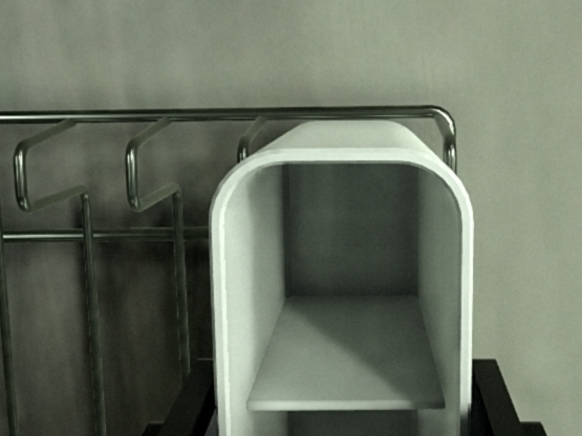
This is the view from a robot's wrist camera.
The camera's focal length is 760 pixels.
The horizontal offset in the image from the tool tip to the wire dish rack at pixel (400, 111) is 1.3 centimetres right.
Measured along the approach axis, the fingertips are short of the wire dish rack by 5.5 centimetres.
The end-effector-frame vertical offset from the gripper line to the wire dish rack comes out to 5.8 centimetres up.
